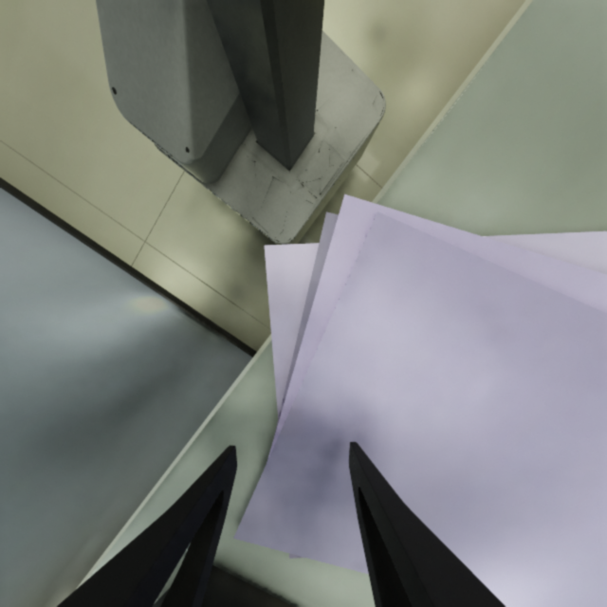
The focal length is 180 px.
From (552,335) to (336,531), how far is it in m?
0.168

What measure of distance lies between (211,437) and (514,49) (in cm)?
23.0

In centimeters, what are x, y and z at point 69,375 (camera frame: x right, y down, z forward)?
(-50.5, 15.5, 38.7)

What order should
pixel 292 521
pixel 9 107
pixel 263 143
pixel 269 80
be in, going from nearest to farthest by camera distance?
pixel 292 521 → pixel 269 80 → pixel 263 143 → pixel 9 107

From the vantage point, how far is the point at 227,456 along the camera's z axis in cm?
7.8

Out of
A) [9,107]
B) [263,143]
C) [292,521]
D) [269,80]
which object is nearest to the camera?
[292,521]

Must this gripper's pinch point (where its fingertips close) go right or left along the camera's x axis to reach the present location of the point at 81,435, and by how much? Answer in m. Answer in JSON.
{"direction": "left", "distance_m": 0.403}

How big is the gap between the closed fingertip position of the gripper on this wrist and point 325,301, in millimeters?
77

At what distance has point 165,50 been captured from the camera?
31.9cm

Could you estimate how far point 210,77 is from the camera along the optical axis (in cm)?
35.4

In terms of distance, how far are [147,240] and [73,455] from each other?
794 mm

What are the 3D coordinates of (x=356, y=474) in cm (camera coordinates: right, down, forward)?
(2.2, 7.3, 7.6)

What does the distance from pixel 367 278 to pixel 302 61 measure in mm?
432

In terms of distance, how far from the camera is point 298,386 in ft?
0.311

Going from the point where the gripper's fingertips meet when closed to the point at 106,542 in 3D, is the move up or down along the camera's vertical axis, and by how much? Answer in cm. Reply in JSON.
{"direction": "down", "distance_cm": 27.6}

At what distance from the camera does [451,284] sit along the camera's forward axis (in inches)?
3.27

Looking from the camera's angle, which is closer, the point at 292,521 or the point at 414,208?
the point at 414,208

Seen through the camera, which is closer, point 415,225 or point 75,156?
point 415,225

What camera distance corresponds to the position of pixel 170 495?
11.6 cm

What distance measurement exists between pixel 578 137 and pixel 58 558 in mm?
615

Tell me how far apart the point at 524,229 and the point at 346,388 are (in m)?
0.114

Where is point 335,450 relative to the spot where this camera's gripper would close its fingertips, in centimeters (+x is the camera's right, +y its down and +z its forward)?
(2.3, 1.0, 1.4)

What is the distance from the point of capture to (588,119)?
7.6 centimetres

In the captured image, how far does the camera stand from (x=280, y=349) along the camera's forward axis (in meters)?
0.093

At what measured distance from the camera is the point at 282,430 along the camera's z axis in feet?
0.324

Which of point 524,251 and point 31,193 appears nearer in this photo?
point 524,251

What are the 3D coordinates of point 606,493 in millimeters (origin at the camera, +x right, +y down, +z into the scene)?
(185, 116, 109)
